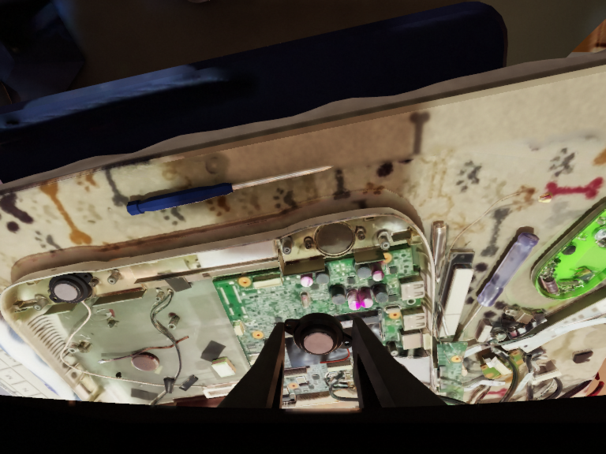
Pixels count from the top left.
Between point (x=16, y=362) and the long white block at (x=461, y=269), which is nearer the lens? the long white block at (x=461, y=269)
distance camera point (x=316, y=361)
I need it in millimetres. 221mm
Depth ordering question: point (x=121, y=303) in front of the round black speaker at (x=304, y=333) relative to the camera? no
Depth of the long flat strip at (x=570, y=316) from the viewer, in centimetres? 20.2cm
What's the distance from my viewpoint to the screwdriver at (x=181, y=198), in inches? 6.4in
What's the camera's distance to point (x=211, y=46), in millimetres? 761mm
